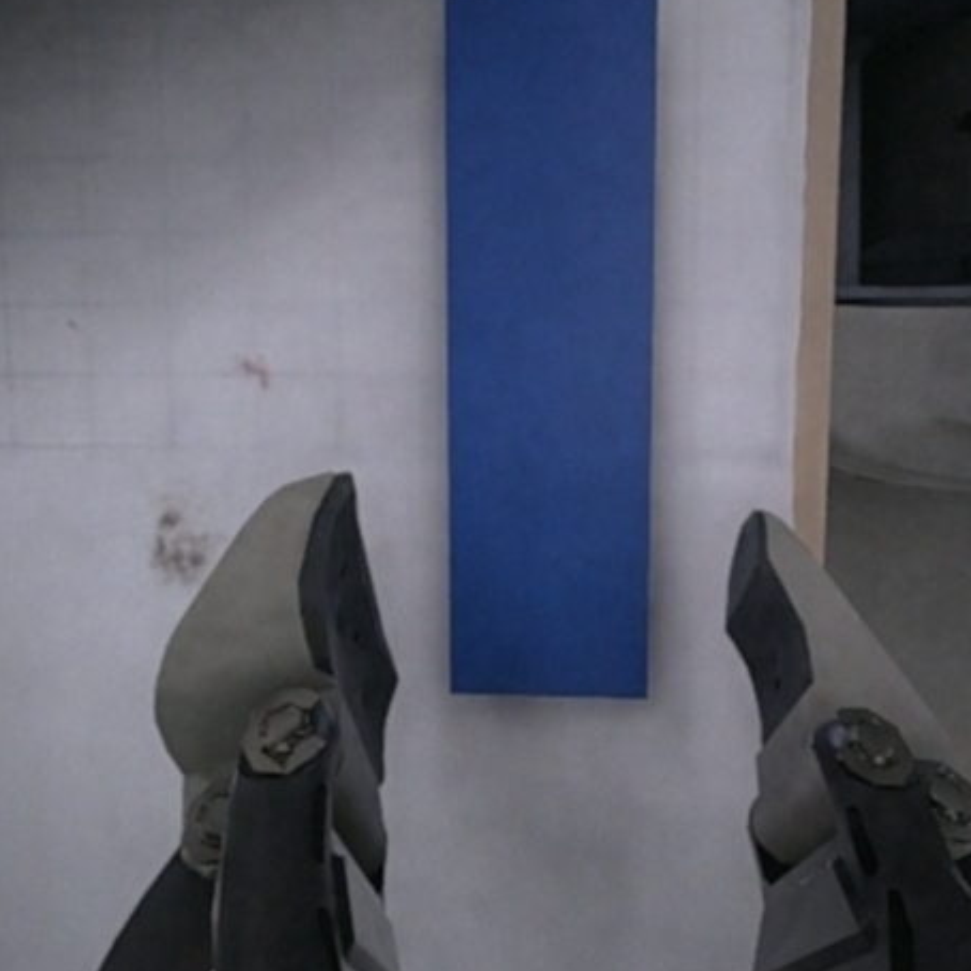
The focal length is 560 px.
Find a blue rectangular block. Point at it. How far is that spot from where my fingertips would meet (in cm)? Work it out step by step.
Where the fingertips would meet: pixel (555, 507), depth ≈ 11.5 cm
Blue rectangular block: pixel (527, 437), depth ≈ 13.7 cm
Ahead = object depth - fingertip depth = 13.7 - 11.5 = 2.2 cm
Right of the fingertips ≈ -0.5 cm
Down from the fingertips ≈ -1.5 cm
Distance = √(ahead² + right² + down²) = √(2.2² + (-0.5)² + (-1.5)²) = 2.7 cm
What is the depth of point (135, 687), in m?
0.163
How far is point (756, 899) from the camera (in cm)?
15.6
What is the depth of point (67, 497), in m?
0.160
